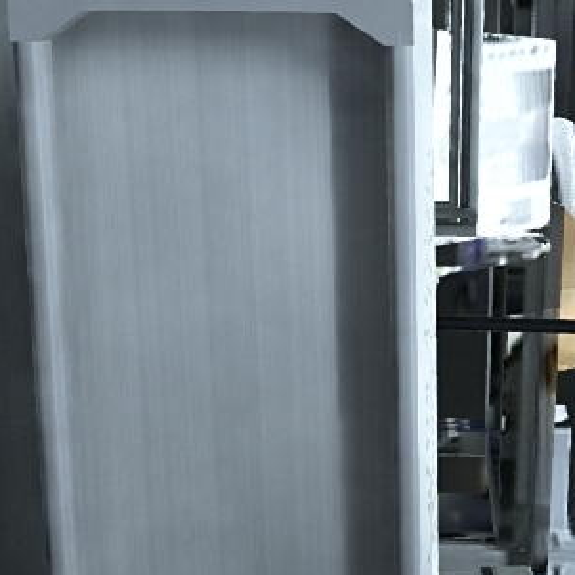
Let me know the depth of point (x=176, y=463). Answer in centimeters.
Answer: Around 13.5 centimeters.
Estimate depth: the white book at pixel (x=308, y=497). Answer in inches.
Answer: Around 5.3 inches.
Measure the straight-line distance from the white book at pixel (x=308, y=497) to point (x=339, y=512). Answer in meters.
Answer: Around 0.003 meters.
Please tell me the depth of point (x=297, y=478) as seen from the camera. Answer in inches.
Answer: Around 5.3 inches.
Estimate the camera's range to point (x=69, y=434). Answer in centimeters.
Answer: Around 13.4 centimeters.
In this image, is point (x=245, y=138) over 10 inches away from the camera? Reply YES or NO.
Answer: NO.
